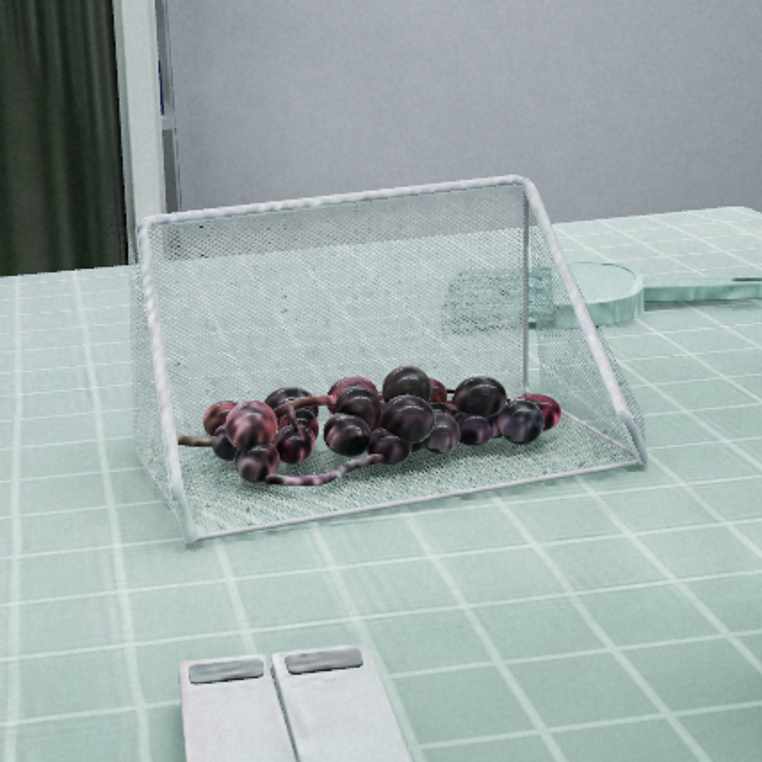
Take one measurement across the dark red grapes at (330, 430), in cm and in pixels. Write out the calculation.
Physical span: about 14.5 cm
Edges: (214, 452), (537, 393)
Span in pixels = sqrt((537 - 214)^2 + (452 - 393)^2) = 328 px
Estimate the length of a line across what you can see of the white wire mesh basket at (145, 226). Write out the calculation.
Physical span: about 20.8 cm
Edges: (132, 386), (589, 307)
Span in pixels = sqrt((589 - 132)^2 + (386 - 307)^2) = 464 px
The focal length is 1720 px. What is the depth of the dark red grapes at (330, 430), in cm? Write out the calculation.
Depth = focal length * physical span / span in pixels = 1720 * 14.5 / 328 = 76.0 cm
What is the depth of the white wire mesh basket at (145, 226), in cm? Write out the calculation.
Depth = focal length * physical span / span in pixels = 1720 * 20.8 / 464 = 77.1 cm
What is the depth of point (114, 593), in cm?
62.6
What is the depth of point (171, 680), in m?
0.551
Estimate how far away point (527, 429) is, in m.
0.741
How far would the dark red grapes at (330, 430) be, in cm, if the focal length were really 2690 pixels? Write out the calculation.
Depth = focal length * physical span / span in pixels = 2690 * 14.5 / 328 = 118.9 cm
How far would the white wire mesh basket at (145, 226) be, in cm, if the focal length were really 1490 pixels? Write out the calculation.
Depth = focal length * physical span / span in pixels = 1490 * 20.8 / 464 = 66.8 cm
